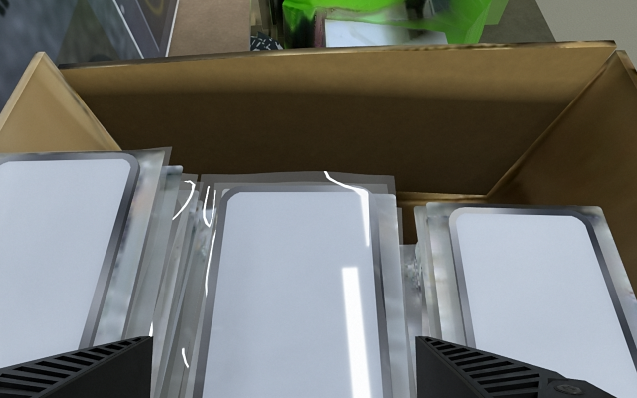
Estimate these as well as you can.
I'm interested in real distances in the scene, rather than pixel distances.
How far are the spot at pixel column 45, row 220 and the spot at pixel column 460, row 352 from each other? Reply in plain English.
Somewhere around 19 cm.

distance camera the spot at pixel column 205, row 106
Reply in plain English.
Close to 31 cm.

Is it the spot at pixel column 322, row 0 or the spot at pixel column 317, row 140 that's closer to the camera? Reply in plain English.
The closer one is the spot at pixel column 317, row 140.

What's the distance to the spot at pixel column 45, row 220 from the camera position? Reply in plain English.
About 18 cm from the camera.

I'd like the distance from the camera to the spot at pixel column 460, row 352. Reply in plain English.
The spot at pixel column 460, row 352 sits about 12 cm away.

